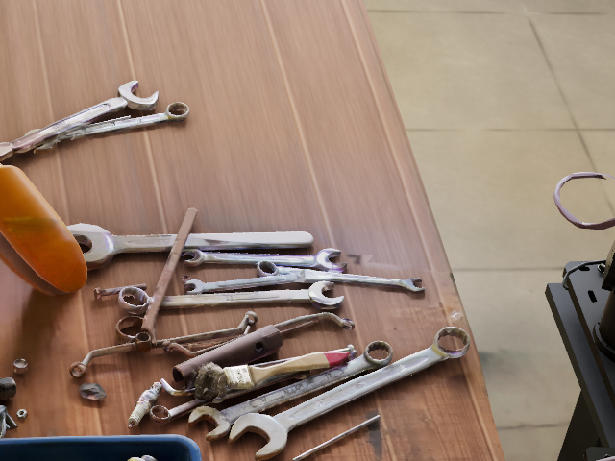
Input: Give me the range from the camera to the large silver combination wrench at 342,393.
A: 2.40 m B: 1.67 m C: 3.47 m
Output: B
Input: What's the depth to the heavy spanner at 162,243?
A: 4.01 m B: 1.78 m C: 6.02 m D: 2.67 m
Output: B
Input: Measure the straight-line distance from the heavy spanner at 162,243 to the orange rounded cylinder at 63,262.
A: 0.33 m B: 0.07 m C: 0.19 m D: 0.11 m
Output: D
